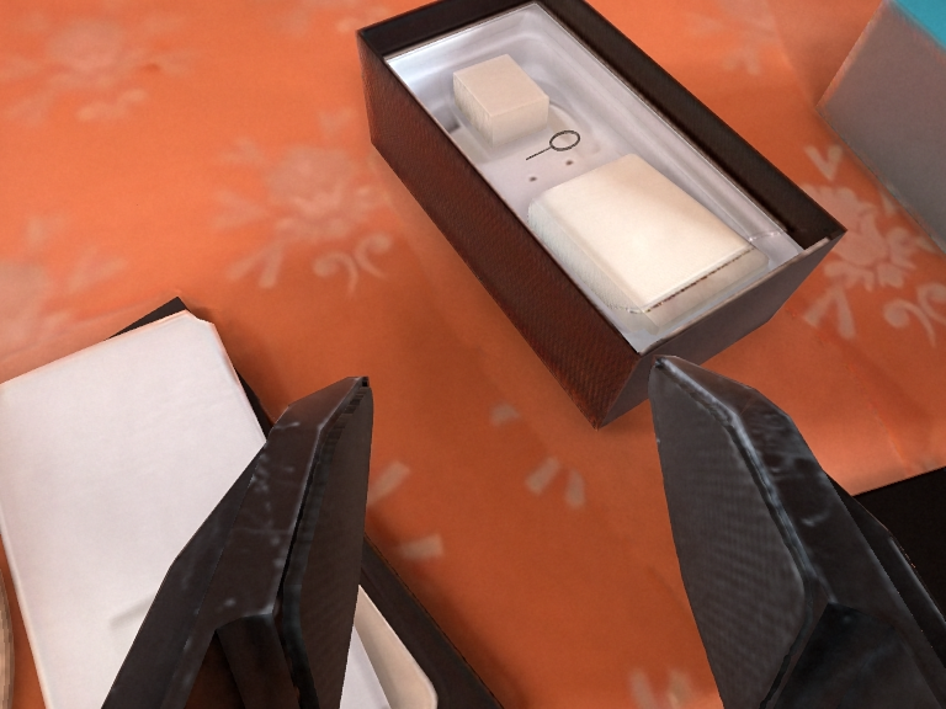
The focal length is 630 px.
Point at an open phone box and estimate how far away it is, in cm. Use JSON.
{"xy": [467, 222], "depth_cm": 25.4}
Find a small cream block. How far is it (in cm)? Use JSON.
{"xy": [504, 86], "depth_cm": 26.9}
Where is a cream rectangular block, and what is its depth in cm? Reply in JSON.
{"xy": [631, 209], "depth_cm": 24.0}
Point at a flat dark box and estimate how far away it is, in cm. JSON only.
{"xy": [448, 661], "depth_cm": 19.7}
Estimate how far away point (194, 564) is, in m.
0.064
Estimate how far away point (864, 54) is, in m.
0.296
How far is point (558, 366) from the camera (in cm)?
24.5
